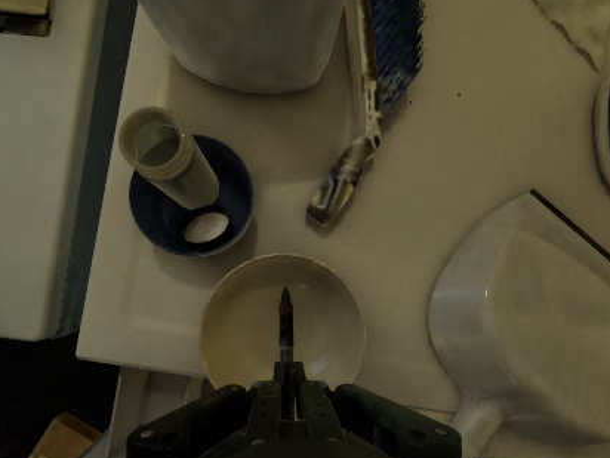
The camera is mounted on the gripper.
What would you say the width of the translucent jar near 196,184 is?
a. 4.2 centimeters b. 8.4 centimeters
a. 4.2 centimeters

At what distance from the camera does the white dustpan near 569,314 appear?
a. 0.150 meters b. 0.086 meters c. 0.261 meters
c. 0.261 meters

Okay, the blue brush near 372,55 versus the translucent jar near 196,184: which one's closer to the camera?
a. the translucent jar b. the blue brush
a. the translucent jar

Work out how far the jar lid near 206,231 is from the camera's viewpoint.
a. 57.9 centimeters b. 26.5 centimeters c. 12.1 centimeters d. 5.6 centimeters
b. 26.5 centimeters

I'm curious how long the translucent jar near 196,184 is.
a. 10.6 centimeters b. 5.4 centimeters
a. 10.6 centimeters

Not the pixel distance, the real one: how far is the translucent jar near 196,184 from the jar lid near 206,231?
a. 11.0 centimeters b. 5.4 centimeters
b. 5.4 centimeters

